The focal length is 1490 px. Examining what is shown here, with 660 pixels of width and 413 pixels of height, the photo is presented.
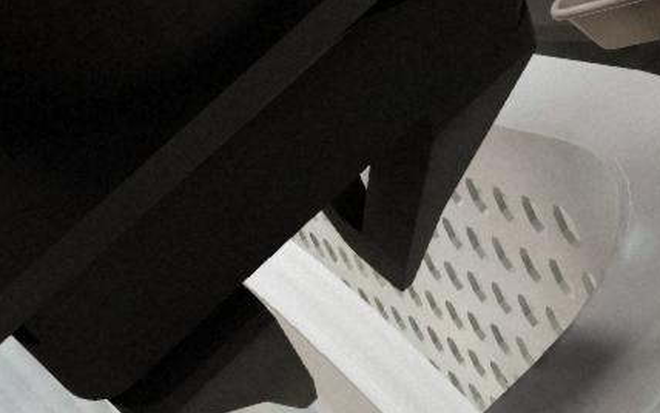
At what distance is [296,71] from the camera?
155 millimetres

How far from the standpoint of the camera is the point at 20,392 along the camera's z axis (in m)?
0.346

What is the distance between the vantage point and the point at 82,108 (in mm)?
150

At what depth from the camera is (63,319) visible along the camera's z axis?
152 millimetres

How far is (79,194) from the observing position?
5.80 inches

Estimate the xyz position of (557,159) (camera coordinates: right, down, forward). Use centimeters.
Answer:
(3.8, -0.8, 25.3)

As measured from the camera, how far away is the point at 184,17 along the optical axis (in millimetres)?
146

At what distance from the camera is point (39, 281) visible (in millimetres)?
146

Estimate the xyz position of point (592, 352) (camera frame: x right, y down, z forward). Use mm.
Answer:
(33, 19, 192)

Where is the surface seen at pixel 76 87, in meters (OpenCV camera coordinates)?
(-0.025, -0.012, 0.148)

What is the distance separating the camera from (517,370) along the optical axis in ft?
1.090

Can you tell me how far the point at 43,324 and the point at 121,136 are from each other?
0.021 metres

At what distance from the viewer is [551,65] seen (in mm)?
270
